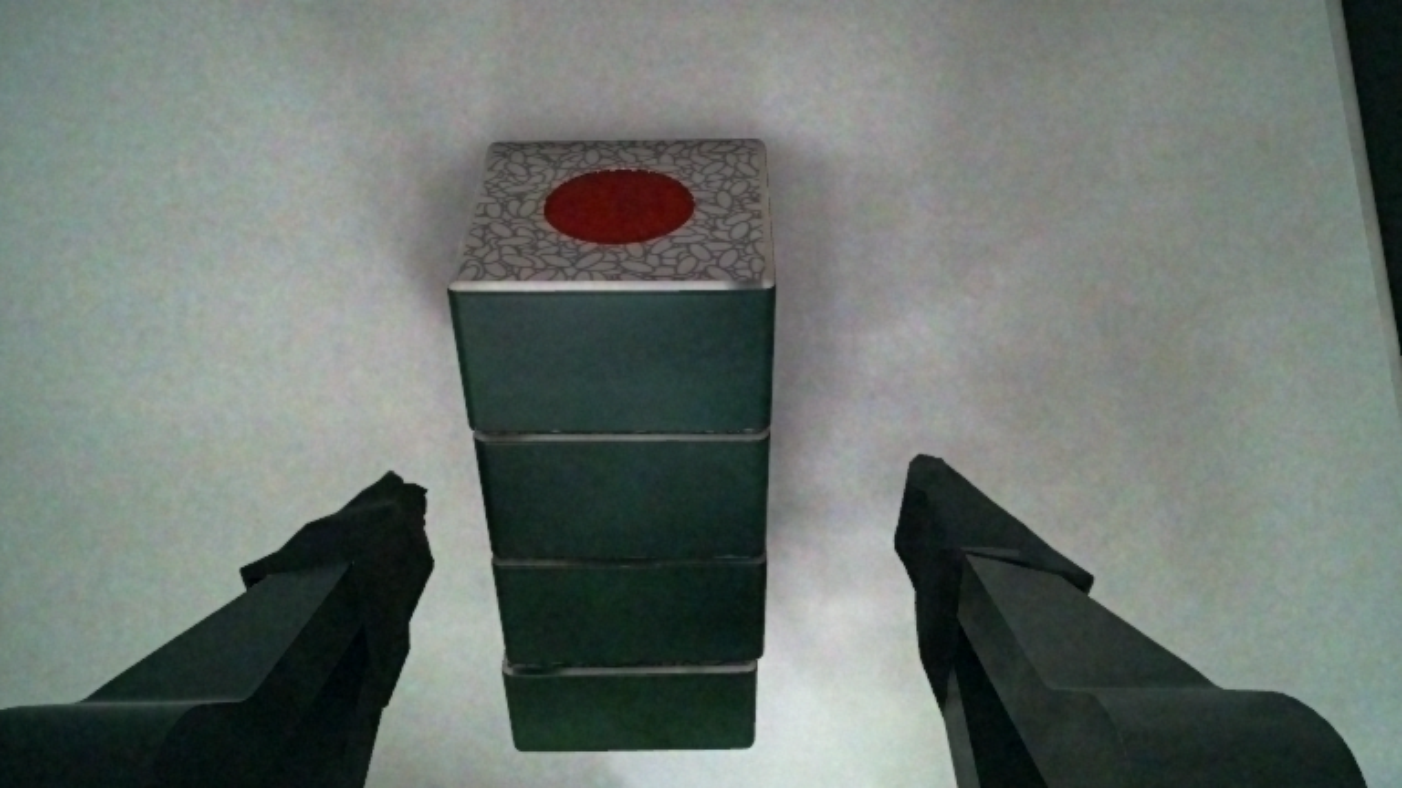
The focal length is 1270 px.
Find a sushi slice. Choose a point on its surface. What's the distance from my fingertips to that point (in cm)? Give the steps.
Where the fingertips would meet: pixel (667, 504), depth ≈ 17.7 cm
Sushi slice: pixel (616, 323), depth ≈ 14.5 cm
Ahead = object depth − fingertip depth = 14.5 − 17.7 = -3.2 cm
Right of the fingertips ≈ -0.5 cm
Down from the fingertips ≈ -2.3 cm
Distance = √(ahead² + right² + down²) = √((-3.2)² + (-0.5)² + (-2.3)²) = 4.0 cm
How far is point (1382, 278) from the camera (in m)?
0.187
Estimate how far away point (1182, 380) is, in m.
0.198
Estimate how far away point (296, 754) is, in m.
0.147
